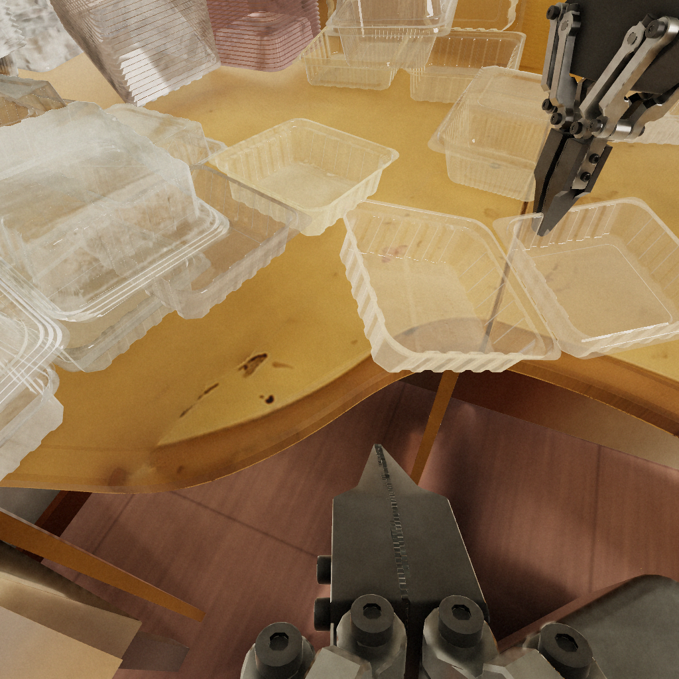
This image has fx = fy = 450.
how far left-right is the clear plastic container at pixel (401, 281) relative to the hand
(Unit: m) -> To be in line with the clear plastic container at pixel (401, 281), the fingertips should slide 0.025 m to the right.
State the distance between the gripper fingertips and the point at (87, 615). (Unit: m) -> Measured at the fingertips, my distance to the point at (87, 615) is 0.429 m.
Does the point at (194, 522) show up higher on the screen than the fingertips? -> Nope.
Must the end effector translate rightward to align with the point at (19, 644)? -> Nope.
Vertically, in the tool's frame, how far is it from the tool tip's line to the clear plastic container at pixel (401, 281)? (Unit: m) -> Seen from the wrist camera, the clear plastic container at pixel (401, 281) sits off the gripper axis vertically, at 0.025 m up.
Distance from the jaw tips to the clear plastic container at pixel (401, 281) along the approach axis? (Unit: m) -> The forward offset of the clear plastic container at pixel (401, 281) from the gripper's fingertips along the approach axis is 0.139 m.
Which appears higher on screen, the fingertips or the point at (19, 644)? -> The fingertips are higher in the image.
